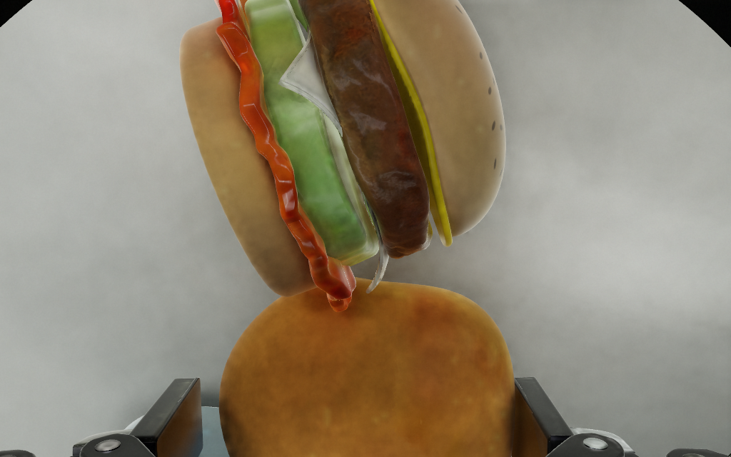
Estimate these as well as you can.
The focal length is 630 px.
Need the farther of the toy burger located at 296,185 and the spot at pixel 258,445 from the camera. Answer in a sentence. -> Between the toy burger located at 296,185 and the spot at pixel 258,445, the one lying at greater depth is the spot at pixel 258,445.
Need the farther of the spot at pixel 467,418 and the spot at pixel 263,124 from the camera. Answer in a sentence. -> Between the spot at pixel 467,418 and the spot at pixel 263,124, the one lying at greater depth is the spot at pixel 467,418.
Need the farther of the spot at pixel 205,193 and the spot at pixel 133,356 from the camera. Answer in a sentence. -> Between the spot at pixel 205,193 and the spot at pixel 133,356, the one lying at greater depth is the spot at pixel 133,356.
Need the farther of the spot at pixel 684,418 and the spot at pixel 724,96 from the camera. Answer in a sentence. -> Between the spot at pixel 684,418 and the spot at pixel 724,96, the one lying at greater depth is the spot at pixel 684,418.
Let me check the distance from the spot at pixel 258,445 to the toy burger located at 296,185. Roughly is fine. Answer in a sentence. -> The spot at pixel 258,445 and the toy burger located at 296,185 are 7 cm apart.
